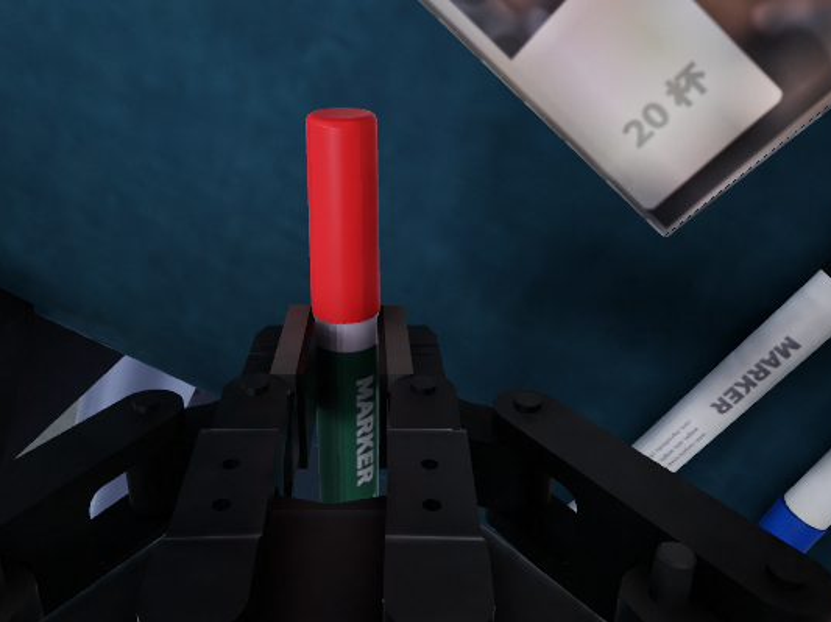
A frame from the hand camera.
axial distance tip to the white marker near x=811, y=331 ... 2.6cm
the white marker near x=811, y=331 horizontal side vs hand ... right
